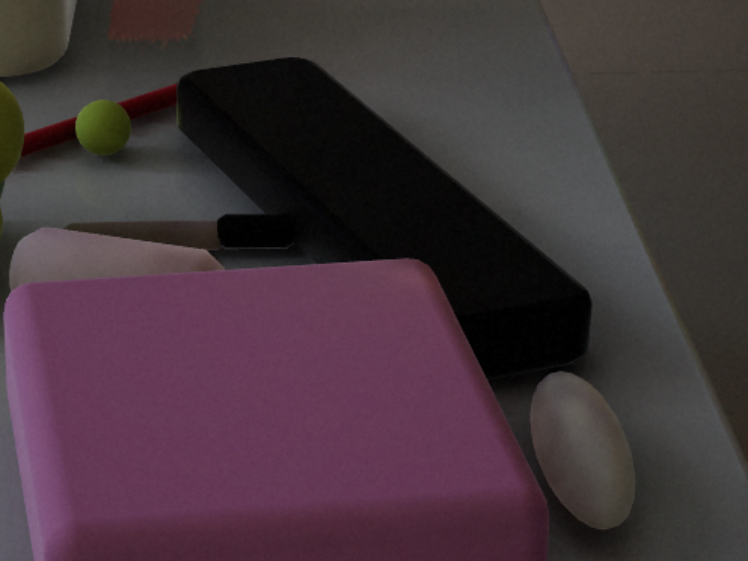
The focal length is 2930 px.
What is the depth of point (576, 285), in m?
0.626
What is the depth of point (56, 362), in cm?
56.2
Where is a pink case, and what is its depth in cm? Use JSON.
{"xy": [257, 527], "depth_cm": 50.8}
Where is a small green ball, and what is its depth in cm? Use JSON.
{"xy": [100, 116], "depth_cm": 72.8}
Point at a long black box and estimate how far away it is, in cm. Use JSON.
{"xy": [290, 168], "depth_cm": 68.6}
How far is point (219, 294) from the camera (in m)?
0.589
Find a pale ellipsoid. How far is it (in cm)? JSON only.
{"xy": [566, 426], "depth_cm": 57.1}
